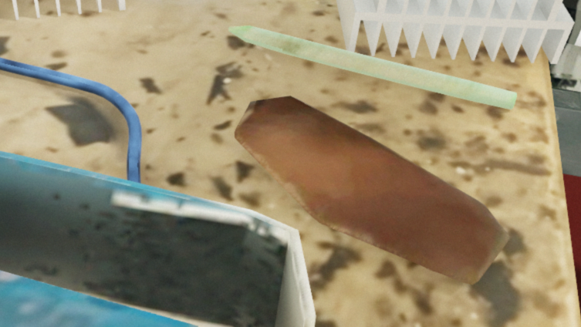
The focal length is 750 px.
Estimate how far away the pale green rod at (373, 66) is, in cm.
33.2
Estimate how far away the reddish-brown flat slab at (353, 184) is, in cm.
27.9
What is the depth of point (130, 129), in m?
0.289
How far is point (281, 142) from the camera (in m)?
0.287
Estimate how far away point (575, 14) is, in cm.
151.3
